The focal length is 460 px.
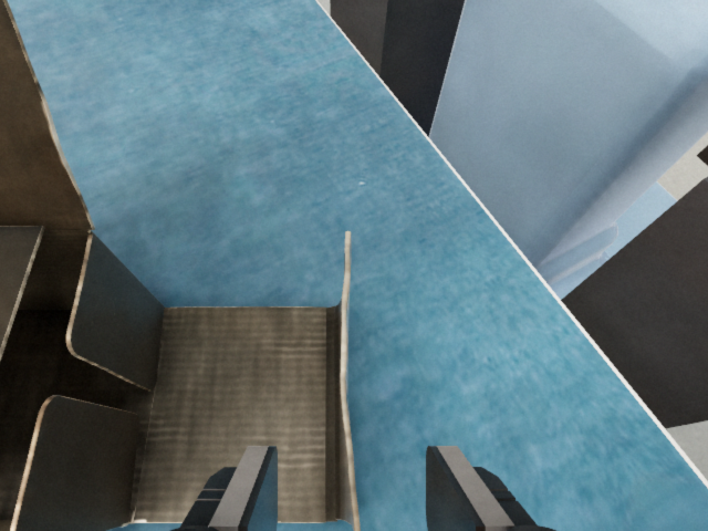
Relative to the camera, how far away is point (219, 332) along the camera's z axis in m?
0.24

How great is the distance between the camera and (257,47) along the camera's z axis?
13.23 inches

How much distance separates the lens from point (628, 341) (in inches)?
16.52

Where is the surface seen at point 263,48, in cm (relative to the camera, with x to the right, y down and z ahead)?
(-6.6, -15.9, 33.6)

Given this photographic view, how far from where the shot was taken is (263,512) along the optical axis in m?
0.09

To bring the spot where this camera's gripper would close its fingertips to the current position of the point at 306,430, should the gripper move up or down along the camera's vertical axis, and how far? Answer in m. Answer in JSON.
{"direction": "down", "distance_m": 0.024}

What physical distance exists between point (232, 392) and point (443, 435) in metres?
0.10

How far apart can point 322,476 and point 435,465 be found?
0.12 metres

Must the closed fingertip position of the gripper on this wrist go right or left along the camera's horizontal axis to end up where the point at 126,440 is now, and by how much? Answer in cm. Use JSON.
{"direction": "left", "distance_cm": 9.9}

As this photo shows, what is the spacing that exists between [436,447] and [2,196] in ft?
0.54

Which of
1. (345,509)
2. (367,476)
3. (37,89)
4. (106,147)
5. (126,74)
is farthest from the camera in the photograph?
(126,74)

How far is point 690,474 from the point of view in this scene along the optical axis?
220mm

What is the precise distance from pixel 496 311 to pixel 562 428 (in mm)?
64

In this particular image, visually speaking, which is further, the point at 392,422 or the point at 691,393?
the point at 691,393

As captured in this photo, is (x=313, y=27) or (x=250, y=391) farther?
(x=313, y=27)

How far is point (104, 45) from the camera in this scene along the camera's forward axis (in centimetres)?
33.2

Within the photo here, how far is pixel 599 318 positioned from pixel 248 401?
353 millimetres

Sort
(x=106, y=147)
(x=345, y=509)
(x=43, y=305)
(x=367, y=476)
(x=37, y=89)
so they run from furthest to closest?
(x=106, y=147)
(x=43, y=305)
(x=367, y=476)
(x=345, y=509)
(x=37, y=89)

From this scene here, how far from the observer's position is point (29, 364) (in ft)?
0.74

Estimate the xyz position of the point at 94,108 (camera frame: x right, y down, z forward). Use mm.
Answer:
(-176, -106, 305)

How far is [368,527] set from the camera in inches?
8.05

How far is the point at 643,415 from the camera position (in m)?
0.23

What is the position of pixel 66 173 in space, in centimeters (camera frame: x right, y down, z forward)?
(-9.6, -3.1, 15.0)

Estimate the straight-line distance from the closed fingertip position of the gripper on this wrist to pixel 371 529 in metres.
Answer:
0.11

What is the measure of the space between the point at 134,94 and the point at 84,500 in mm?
258

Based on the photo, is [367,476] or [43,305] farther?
[43,305]

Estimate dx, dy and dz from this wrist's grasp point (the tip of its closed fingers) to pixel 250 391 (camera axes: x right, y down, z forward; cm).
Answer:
(-5.1, 0.8, 11.7)
